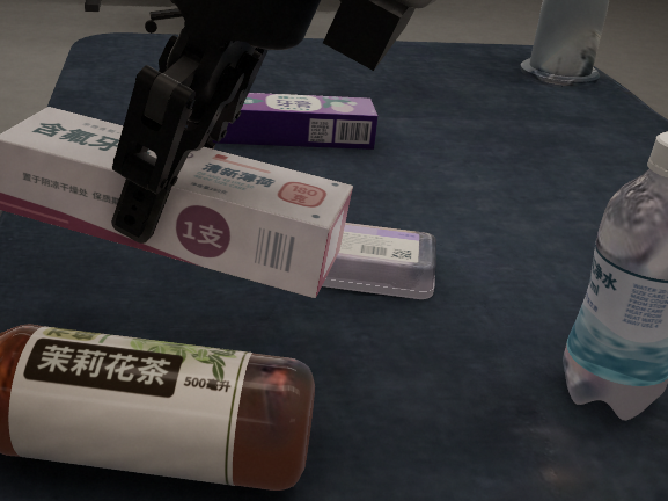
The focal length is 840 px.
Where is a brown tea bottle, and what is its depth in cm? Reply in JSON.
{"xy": [61, 403], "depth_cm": 39.2}
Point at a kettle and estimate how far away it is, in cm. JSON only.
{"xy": [563, 23], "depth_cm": 105.3}
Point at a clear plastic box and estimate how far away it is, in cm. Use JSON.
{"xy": [361, 255], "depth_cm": 59.2}
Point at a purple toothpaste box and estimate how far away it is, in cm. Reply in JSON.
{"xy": [293, 118], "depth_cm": 81.3}
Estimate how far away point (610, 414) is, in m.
0.498
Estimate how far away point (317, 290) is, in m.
0.441
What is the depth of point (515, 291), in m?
0.615
